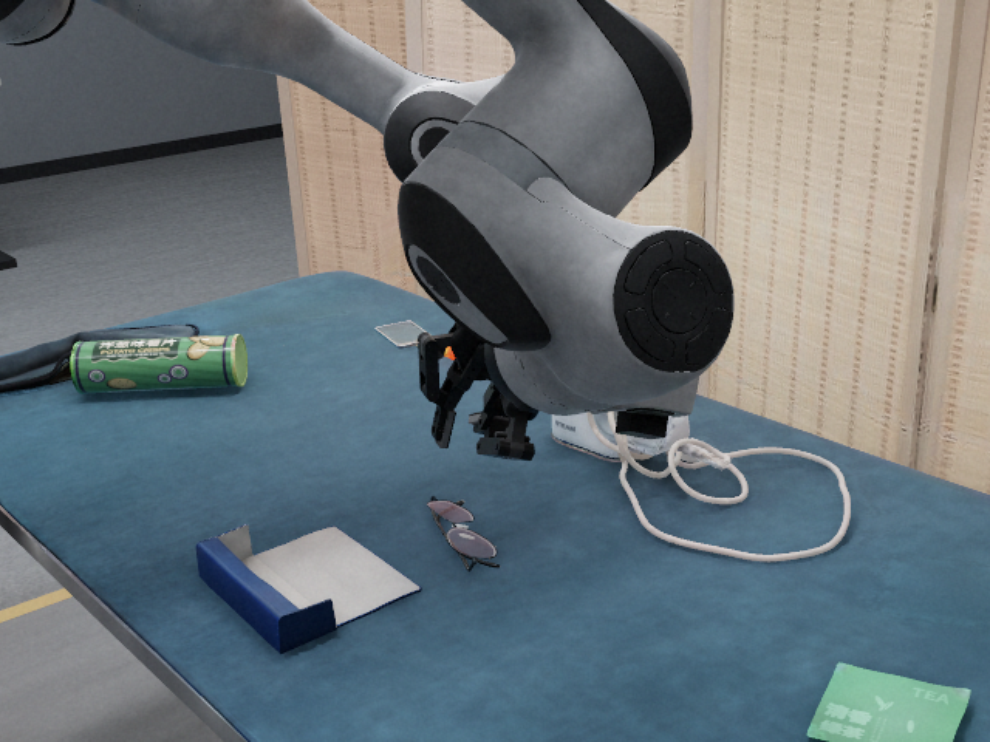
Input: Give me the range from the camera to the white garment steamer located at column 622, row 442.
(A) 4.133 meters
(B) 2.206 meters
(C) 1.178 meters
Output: (C) 1.178 meters
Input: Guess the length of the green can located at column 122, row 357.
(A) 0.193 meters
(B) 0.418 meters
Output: (A) 0.193 meters
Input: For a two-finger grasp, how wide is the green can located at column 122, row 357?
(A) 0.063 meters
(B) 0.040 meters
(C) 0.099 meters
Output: (A) 0.063 meters
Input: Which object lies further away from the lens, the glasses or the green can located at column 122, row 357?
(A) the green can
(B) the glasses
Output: (A) the green can
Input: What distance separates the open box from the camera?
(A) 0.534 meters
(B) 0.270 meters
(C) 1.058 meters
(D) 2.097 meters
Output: (C) 1.058 meters
